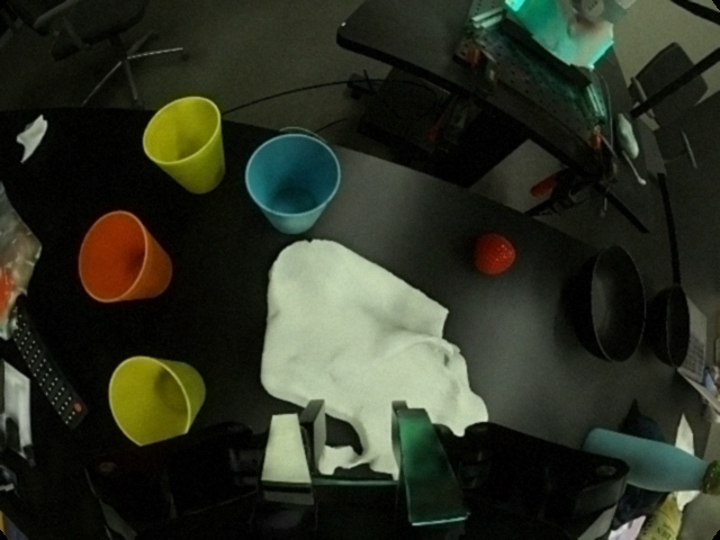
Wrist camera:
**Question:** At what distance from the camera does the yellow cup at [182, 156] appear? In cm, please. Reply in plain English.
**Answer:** In camera coordinates, the yellow cup at [182, 156] has a depth of 29.2 centimetres.

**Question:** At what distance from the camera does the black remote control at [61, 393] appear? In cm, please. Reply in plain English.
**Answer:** In camera coordinates, the black remote control at [61, 393] has a depth of 21.1 centimetres.

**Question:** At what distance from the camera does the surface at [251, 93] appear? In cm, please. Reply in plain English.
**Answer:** In camera coordinates, the surface at [251, 93] has a depth of 113.2 centimetres.

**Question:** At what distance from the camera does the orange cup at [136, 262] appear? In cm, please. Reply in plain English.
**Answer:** In camera coordinates, the orange cup at [136, 262] has a depth of 27.3 centimetres.

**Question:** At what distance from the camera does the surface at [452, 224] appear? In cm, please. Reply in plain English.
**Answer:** In camera coordinates, the surface at [452, 224] has a depth of 35.8 centimetres.

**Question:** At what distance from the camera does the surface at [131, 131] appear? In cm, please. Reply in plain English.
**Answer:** In camera coordinates, the surface at [131, 131] has a depth of 29.8 centimetres.

